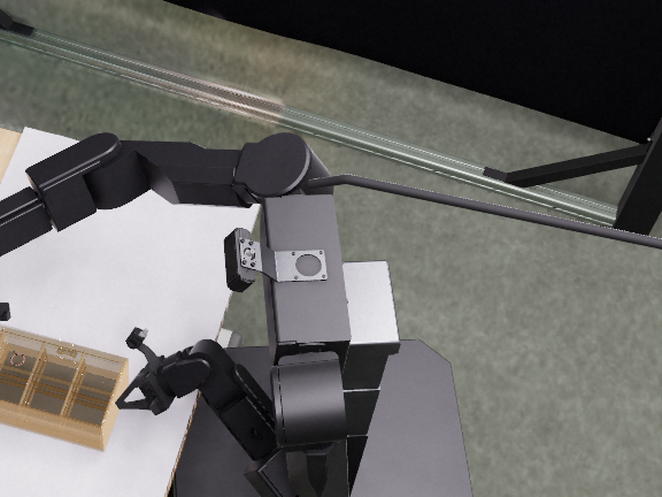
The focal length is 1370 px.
The point at x=277, y=138 appears at a camera distance of 222 centimeters.
The point at x=93, y=237 appears at a camera distance of 264 centimeters.
The point at x=161, y=396 appears at a camera distance of 228 centimeters.
The point at x=41, y=228 appears at a camera distance of 236 centimeters.
The point at x=114, y=214 appears at a camera distance of 267 centimeters.
The point at x=259, y=433 appears at a camera distance of 229 centimeters.
